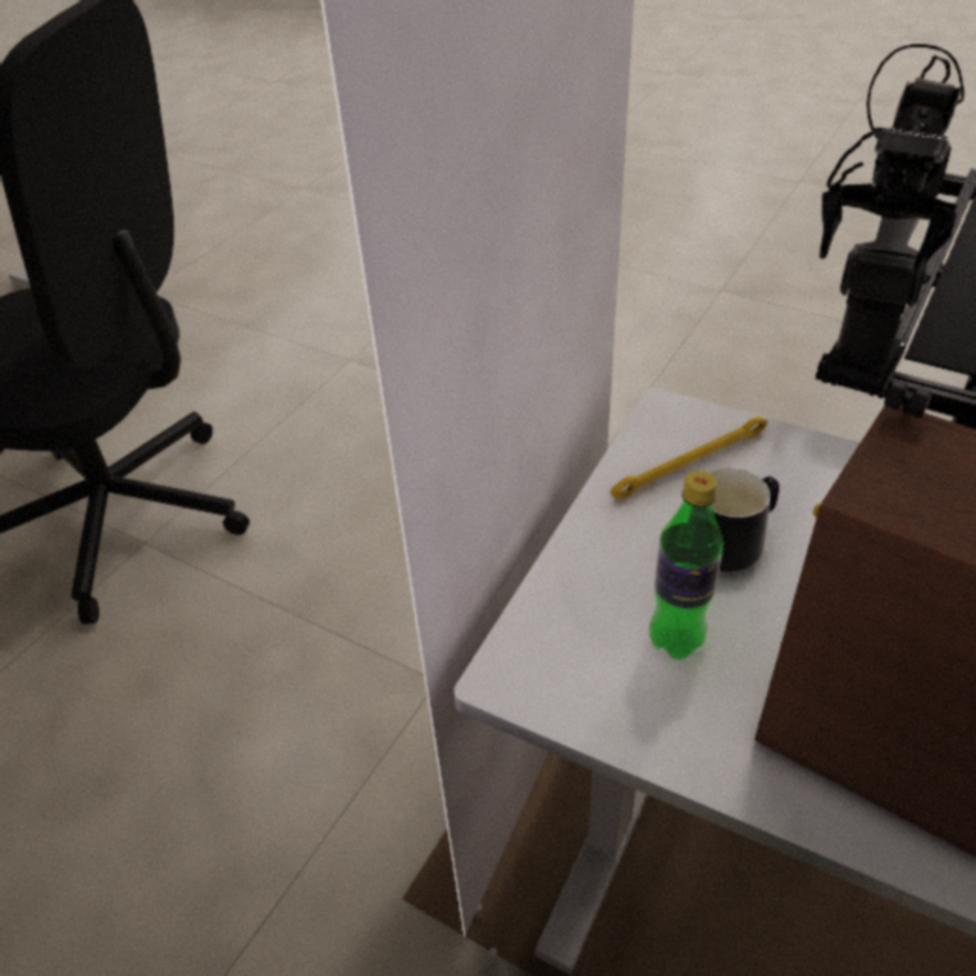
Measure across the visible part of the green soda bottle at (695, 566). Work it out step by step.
Real span ≈ 6.0 cm
Endpoints: (657, 561), (719, 569)
Span in the image = √((719 - 657)² + (569 - 561)²) = 63 px
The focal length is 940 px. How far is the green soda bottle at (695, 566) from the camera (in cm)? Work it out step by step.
Depth = focal length · real span / span in the image = 940 · 6.0 / 63 = 89.5 cm
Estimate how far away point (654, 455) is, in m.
1.257
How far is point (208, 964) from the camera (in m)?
1.477
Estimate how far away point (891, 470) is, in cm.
73.5
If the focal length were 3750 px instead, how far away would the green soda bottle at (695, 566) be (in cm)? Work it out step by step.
Depth = focal length · real span / span in the image = 3750 · 6.0 / 63 = 357.1 cm
